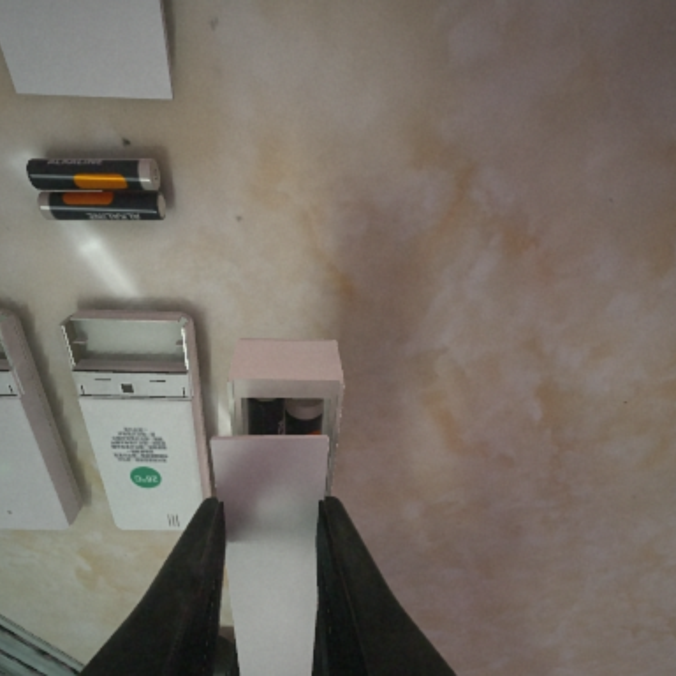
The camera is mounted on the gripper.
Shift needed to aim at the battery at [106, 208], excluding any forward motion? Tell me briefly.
2.4 inches left and 2.5 inches up.

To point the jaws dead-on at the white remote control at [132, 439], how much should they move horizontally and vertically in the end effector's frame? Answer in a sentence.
It's 2.7 inches left and 1.7 inches down in the gripper's frame.

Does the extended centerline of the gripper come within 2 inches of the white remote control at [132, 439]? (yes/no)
no

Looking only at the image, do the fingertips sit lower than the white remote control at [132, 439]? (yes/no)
Yes.

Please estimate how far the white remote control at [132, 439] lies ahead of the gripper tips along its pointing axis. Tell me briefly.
3.0 inches.

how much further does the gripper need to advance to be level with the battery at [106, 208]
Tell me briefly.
3.2 inches more.

